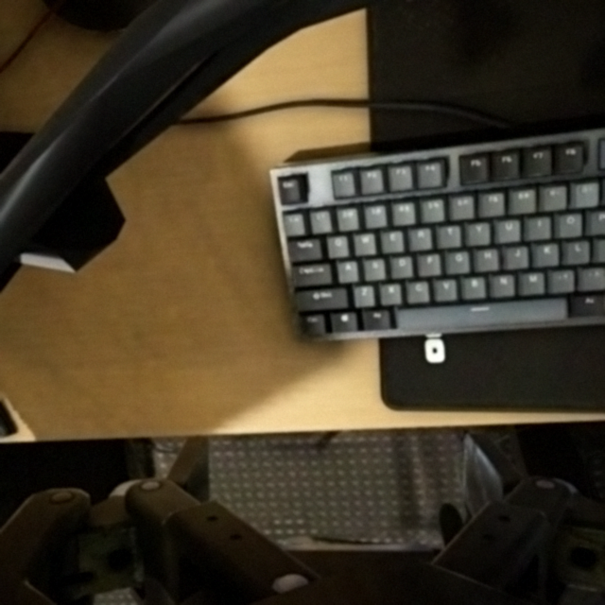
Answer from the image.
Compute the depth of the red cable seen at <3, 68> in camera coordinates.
~47.3 cm.
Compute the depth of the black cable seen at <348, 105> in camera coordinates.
~44.8 cm.
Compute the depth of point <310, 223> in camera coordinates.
~45.5 cm.
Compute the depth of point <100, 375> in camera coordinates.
~54.9 cm.
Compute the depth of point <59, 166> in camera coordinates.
~4.1 cm.
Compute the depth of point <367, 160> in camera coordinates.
~43.3 cm.
